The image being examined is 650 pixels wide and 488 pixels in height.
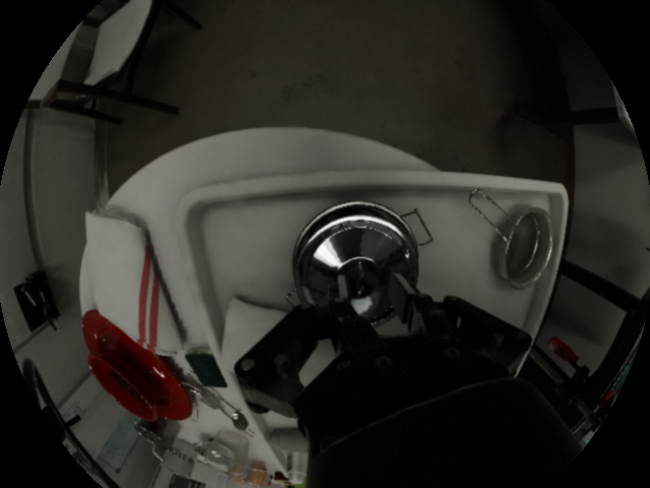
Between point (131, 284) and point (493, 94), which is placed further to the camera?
point (493, 94)

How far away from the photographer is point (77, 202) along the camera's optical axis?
64.9cm

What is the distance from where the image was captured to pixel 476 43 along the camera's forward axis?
678 millimetres

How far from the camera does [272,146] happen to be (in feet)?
0.60

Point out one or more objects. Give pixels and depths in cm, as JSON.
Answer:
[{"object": "armchair", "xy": [148, 104], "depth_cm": 60.1}, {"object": "red striped towel", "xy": [110, 239], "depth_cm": 16.7}, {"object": "red bowl", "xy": [126, 371], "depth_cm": 21.4}, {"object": "clear measuring jug", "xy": [232, 458], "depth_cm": 24.2}]

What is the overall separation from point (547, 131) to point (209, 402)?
1.91m

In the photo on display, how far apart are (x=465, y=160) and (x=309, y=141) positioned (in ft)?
3.29

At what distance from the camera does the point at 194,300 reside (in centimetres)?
19.1

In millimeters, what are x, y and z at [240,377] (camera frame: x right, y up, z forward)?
(-30, -48, 68)

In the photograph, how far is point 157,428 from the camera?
10.15 inches

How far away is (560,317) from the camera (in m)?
0.91

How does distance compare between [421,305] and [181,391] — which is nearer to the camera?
[421,305]

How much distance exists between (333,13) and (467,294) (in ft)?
4.00

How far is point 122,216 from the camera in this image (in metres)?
0.19

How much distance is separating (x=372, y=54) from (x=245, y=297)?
3.498ft

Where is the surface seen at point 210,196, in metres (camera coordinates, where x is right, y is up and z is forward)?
(-0.093, 0.038, 0.166)

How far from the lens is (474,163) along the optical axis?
0.87 meters

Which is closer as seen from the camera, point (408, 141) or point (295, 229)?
point (295, 229)
